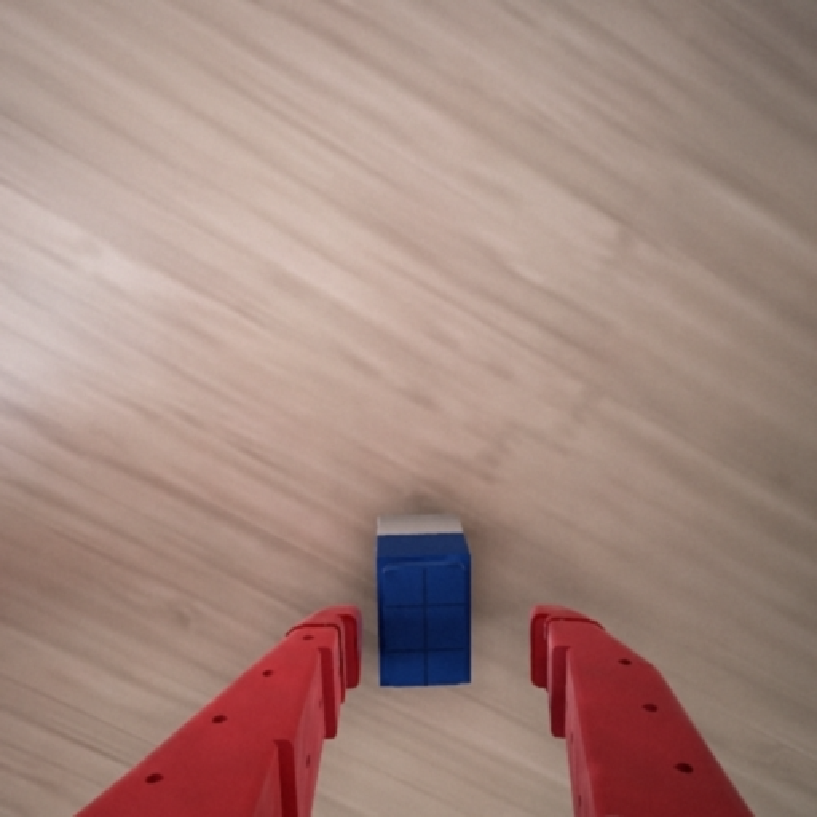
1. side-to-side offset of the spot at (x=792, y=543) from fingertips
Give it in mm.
72mm right or so.
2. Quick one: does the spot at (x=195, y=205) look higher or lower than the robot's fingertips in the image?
The spot at (x=195, y=205) is higher in the image.
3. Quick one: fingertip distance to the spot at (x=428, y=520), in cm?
About 2cm from the spot at (x=428, y=520).
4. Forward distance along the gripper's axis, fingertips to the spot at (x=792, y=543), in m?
0.02m from the fingertips.
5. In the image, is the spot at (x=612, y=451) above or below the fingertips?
In the image, the spot at (x=612, y=451) is above the fingertips.
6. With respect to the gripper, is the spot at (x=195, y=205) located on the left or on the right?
I'm going with left.
